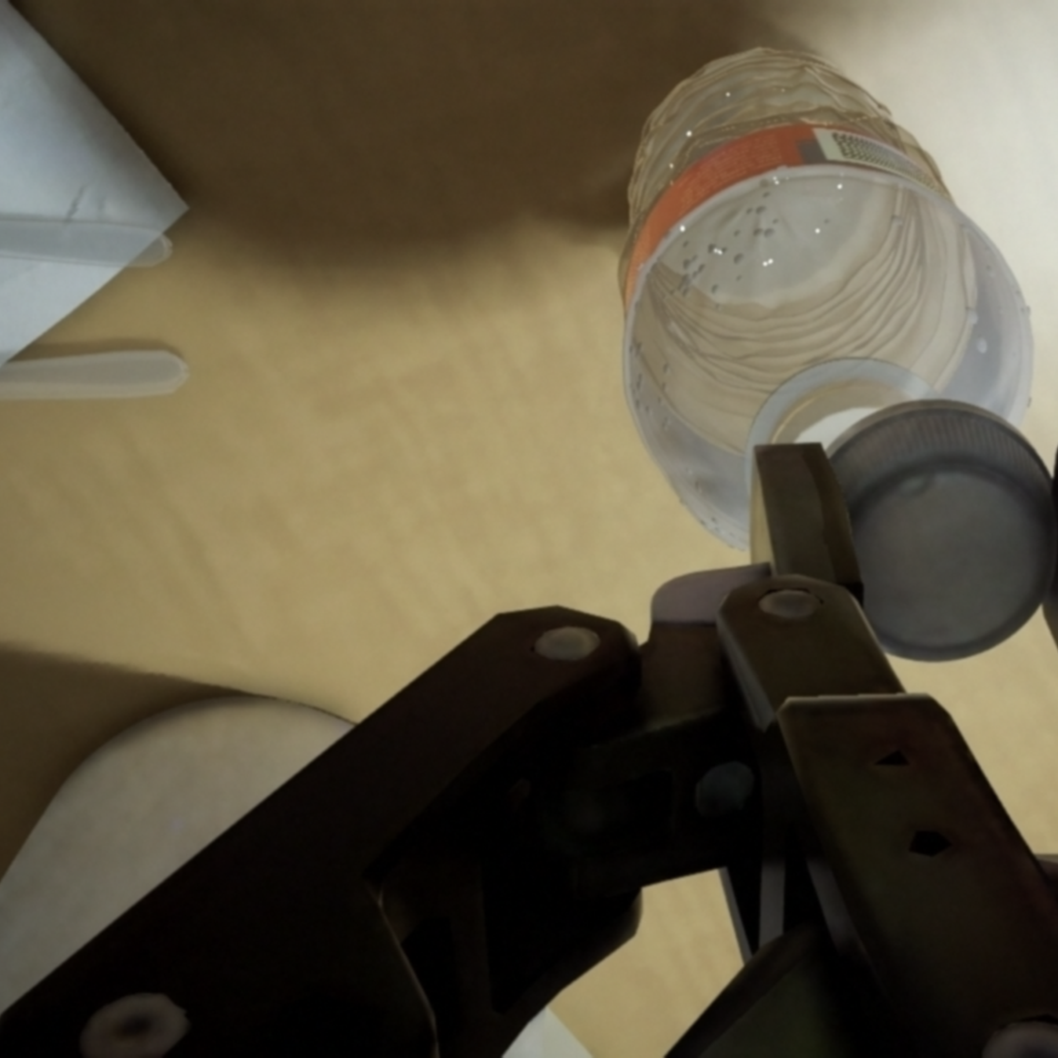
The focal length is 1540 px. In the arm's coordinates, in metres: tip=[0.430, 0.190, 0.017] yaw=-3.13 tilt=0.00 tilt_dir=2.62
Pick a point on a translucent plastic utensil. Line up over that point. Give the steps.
Translucent plastic utensil: pixel (40, 245)
Spot straight below the gripper: (896, 439)
Gap right in the image ~ -0.182 m
Gap up in the image ~ -0.021 m (measured parallel to the ground, though from here the point appears above the landing spot)
Image right, in the arm's axes = (cos(yaw), sin(yaw)) = (cos(-3.13), sin(-3.13)) = (-1.000, -0.012)
Image up, in the arm's axes = (-sin(yaw), cos(yaw)) = (0.012, -1.000)
Move = gap right * image right + gap up * image up = -0.182 * (-1.000, -0.012) + (-0.021) * (0.012, -1.000) = (0.182, 0.023) m
New position = tip + move = (0.430, 0.190) + (0.182, 0.023) = (0.612, 0.213) m
Length of the move = sqrt(0.182**2 + 0.023**2) = 0.183 m
Lined up before the move (within 0.02 m)? 0.183 >= 0.02, so no
